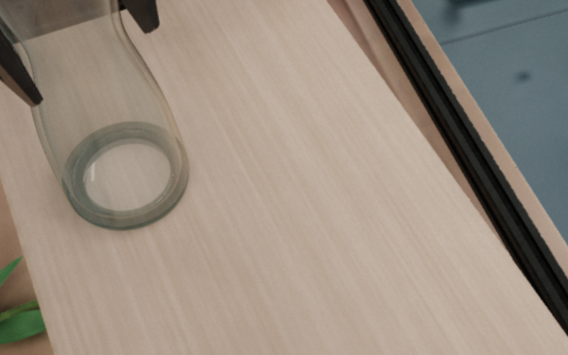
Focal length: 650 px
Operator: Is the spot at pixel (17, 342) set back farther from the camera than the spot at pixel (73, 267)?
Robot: Yes
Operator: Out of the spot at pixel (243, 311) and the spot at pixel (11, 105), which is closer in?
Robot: The spot at pixel (243, 311)
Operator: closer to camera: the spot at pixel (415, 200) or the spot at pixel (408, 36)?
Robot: The spot at pixel (415, 200)
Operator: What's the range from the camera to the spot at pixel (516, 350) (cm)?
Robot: 27.2 cm
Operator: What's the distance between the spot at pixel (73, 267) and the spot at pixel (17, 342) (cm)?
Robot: 17.0 cm
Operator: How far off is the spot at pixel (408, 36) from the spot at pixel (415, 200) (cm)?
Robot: 27.1 cm
